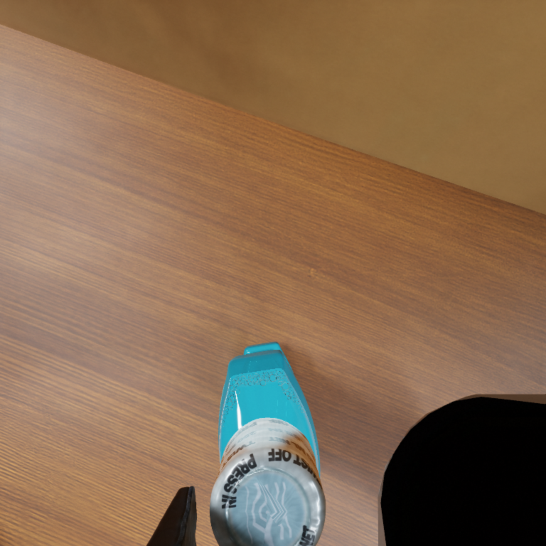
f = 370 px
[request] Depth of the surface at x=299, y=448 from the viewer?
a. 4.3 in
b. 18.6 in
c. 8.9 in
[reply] a
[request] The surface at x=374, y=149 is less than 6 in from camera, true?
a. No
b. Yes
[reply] a
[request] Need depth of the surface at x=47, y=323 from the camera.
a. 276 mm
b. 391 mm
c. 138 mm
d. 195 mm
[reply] a
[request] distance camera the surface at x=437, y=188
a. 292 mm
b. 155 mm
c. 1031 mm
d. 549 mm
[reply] a
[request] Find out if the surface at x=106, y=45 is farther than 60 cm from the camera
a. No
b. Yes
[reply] a
